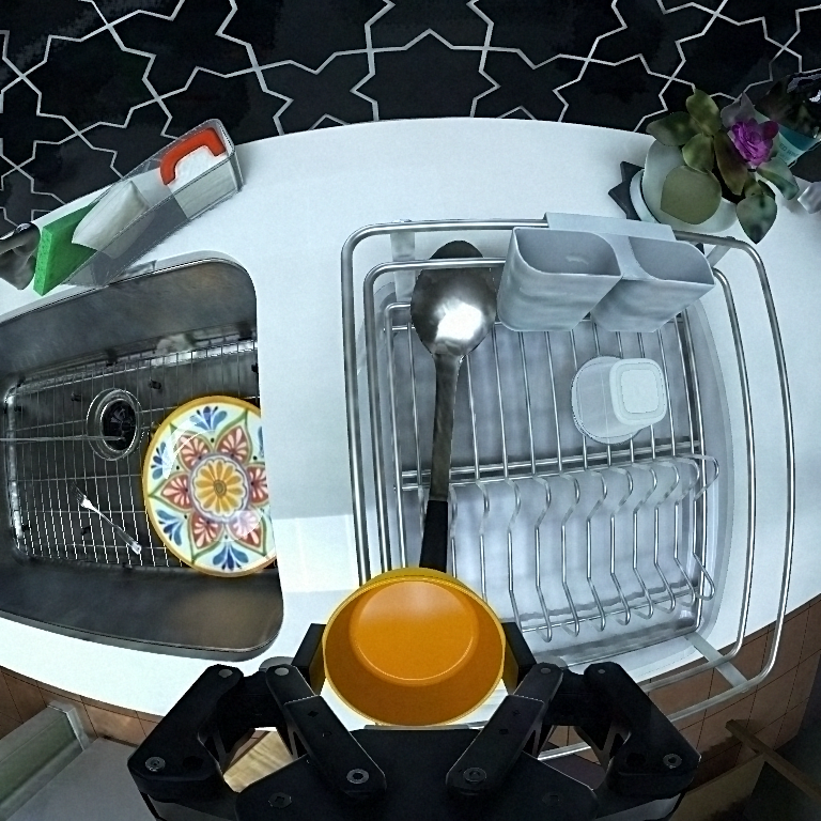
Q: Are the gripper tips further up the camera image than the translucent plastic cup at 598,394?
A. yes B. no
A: B.
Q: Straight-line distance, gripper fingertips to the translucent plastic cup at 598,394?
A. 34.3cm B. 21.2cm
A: B.
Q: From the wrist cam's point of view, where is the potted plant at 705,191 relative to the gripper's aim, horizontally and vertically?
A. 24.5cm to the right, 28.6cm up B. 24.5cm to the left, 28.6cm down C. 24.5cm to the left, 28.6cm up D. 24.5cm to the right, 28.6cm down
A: A.
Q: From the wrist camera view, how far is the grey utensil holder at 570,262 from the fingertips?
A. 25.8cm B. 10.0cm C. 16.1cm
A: A.
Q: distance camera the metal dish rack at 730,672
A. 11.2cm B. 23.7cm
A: B.
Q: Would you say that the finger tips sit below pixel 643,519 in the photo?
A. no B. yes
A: B.
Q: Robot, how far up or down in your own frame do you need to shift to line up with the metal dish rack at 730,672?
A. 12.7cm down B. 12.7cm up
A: A.
